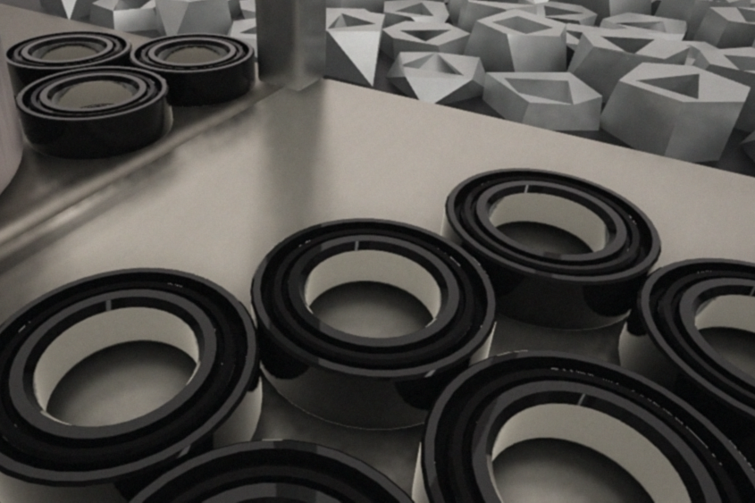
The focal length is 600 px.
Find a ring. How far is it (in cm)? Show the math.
Pixel: (672, 468)
Edge pixels: (423, 426), (715, 426)
Size in the image = 715 − 423 = 292 px
Physical size ≈ 6.8 cm
Depth = focal length × physical size ÷ size in the image = 600 × 6.8 ÷ 292 = 14.0 cm
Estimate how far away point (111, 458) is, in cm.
13.0
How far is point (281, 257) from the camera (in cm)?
19.5
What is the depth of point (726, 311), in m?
0.186
